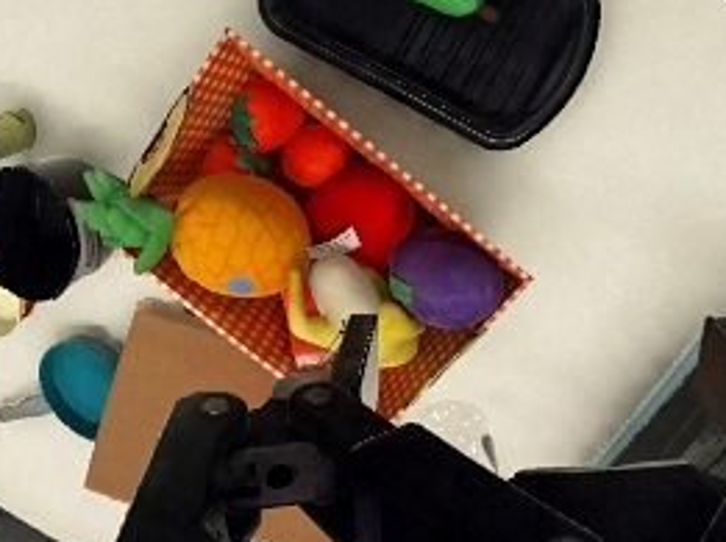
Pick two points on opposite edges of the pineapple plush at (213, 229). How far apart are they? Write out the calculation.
Real span ~ 7.9 cm
Edge pixels: (201, 285), (227, 172)
Apparent span = sqrt((227 - 201)**2 + (285 - 172)**2) = 116 px
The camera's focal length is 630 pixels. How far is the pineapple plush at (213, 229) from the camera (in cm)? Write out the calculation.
Distance = focal length * real span / apparent span = 630 * 7.9 / 116 = 42.9 cm
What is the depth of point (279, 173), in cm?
49.6
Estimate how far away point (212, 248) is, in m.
0.389
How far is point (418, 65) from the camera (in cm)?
48.2
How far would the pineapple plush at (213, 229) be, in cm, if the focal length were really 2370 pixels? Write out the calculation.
Distance = focal length * real span / apparent span = 2370 * 7.9 / 116 = 161.4 cm
